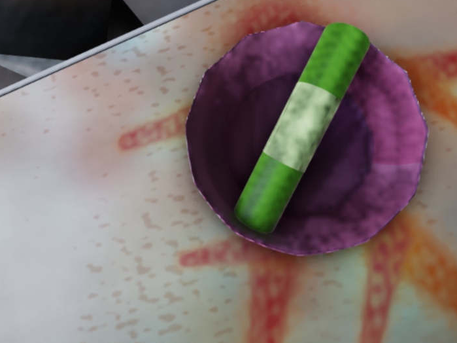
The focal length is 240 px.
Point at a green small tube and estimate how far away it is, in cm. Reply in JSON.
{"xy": [308, 121], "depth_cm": 6.9}
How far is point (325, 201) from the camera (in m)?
0.09
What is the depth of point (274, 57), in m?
0.09
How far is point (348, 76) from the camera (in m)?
0.07
